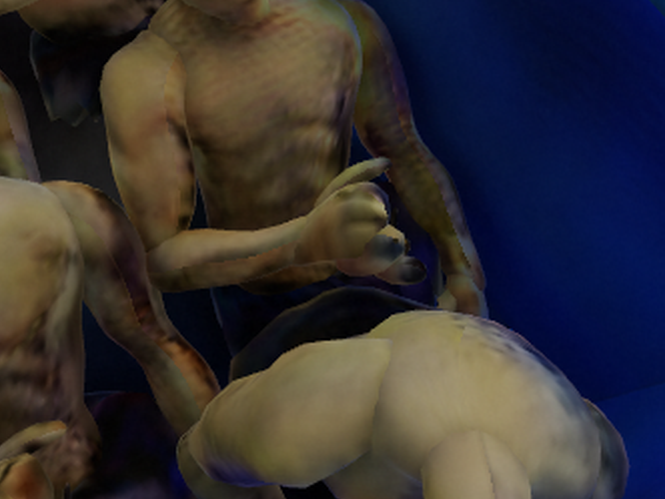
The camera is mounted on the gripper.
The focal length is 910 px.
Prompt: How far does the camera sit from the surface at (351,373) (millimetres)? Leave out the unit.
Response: 140

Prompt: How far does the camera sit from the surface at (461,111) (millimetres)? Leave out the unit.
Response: 233

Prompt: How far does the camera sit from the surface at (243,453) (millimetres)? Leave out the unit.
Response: 147

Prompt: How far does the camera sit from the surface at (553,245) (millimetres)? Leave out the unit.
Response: 234

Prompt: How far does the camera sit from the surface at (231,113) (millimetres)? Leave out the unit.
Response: 214

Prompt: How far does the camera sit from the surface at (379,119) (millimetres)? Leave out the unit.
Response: 239

